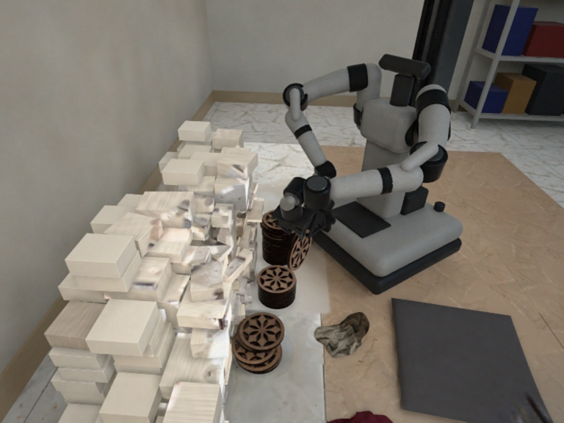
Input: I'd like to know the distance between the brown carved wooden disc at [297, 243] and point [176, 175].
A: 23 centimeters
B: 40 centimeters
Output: B
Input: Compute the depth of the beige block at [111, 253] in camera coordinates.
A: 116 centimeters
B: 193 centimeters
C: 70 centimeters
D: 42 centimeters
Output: C
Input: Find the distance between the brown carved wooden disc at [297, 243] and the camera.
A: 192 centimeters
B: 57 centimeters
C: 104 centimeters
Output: C
